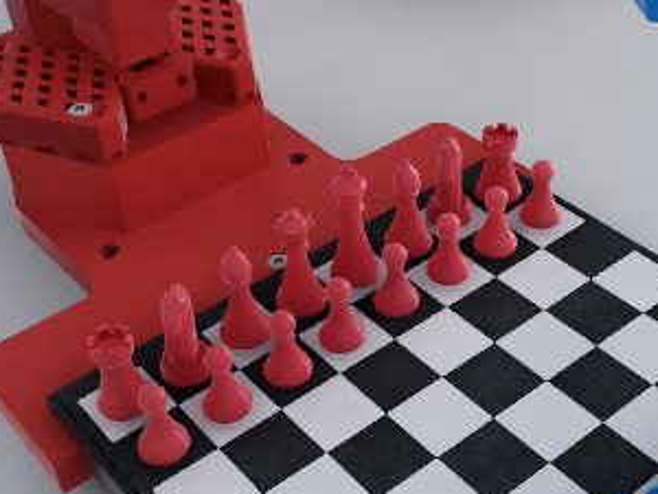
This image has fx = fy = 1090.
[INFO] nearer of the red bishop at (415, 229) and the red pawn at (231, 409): The red pawn.
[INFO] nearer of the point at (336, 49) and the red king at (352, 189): The red king at (352, 189).
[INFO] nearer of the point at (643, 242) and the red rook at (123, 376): The red rook at (123, 376).
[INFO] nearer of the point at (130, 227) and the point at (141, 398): The point at (141, 398).
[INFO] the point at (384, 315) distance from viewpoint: 344mm.
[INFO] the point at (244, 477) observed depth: 298mm.
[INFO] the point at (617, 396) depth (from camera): 311mm.
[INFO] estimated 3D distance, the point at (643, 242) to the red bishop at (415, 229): 90mm.
